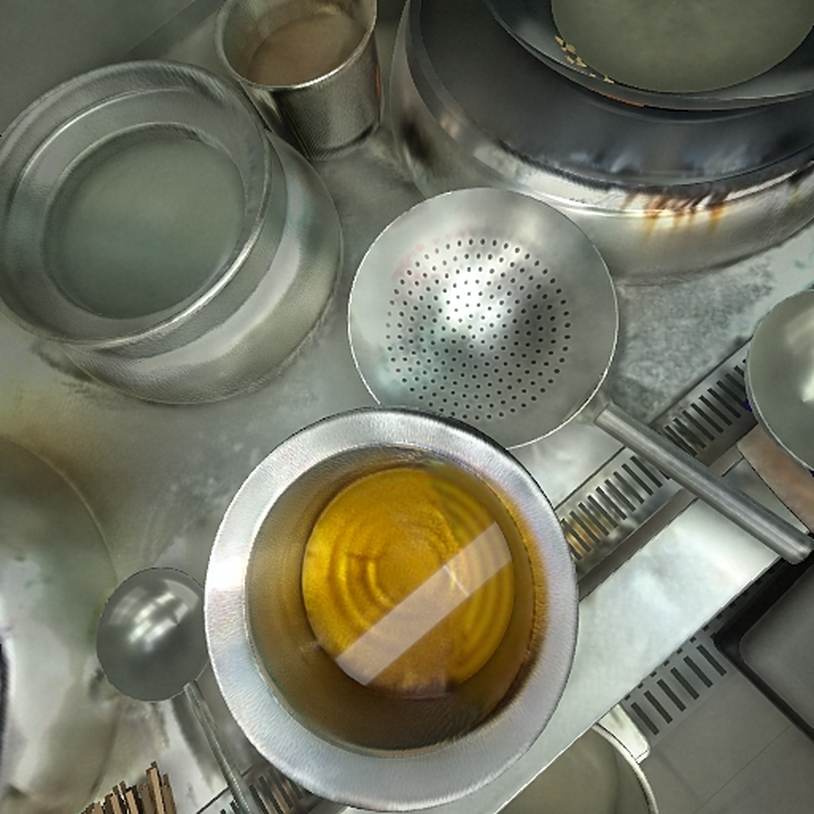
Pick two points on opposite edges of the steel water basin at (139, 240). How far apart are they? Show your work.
True size ~ 36.6 cm
Edge pixels: (171, 59), (171, 403)
Size in the image = 403 - 59 = 344 px
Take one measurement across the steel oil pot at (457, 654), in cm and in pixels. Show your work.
True size ~ 27.7 cm
Edge pixels: (203, 608), (578, 608)
Size in the image = 578 - 203 = 375 px
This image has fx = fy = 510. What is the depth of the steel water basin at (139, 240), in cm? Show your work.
Depth = focal length * true size / size in the image = 510 * 36.6 / 344 = 54.3 cm
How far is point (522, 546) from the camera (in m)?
0.383
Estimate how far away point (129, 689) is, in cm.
50.4
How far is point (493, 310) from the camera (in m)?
0.571
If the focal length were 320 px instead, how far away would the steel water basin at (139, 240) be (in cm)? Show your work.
Depth = focal length * true size / size in the image = 320 * 36.6 / 344 = 34.0 cm
